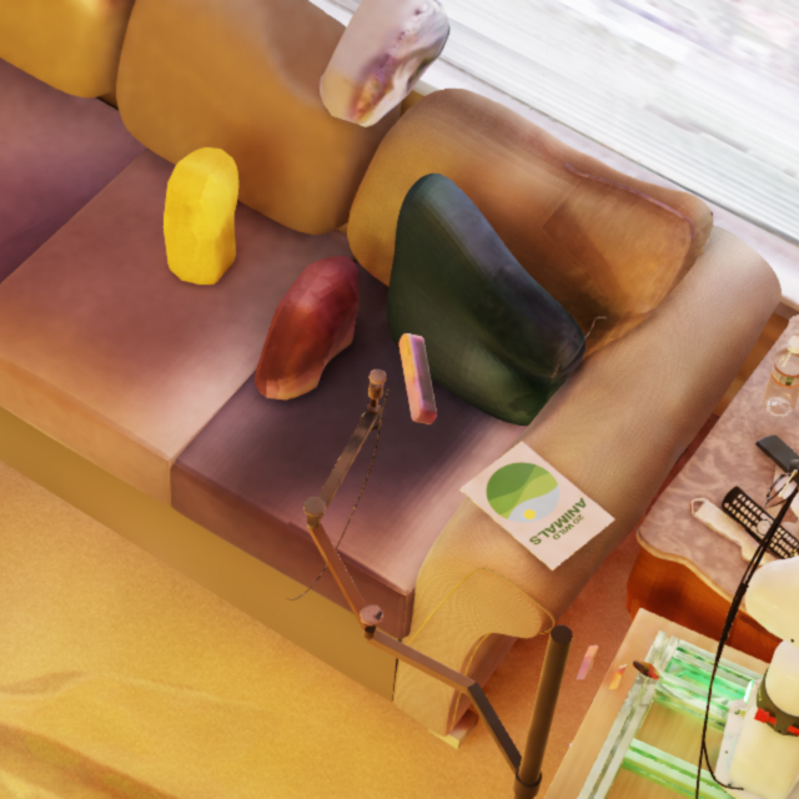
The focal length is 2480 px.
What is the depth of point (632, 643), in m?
4.150
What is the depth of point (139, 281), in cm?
485.5
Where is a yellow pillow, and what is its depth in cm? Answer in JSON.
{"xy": [210, 226], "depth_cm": 472.1}
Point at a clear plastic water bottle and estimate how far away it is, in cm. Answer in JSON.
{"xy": [793, 370], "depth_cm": 453.6}
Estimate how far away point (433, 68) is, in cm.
519.8
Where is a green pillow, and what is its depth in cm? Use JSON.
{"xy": [487, 299], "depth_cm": 442.6}
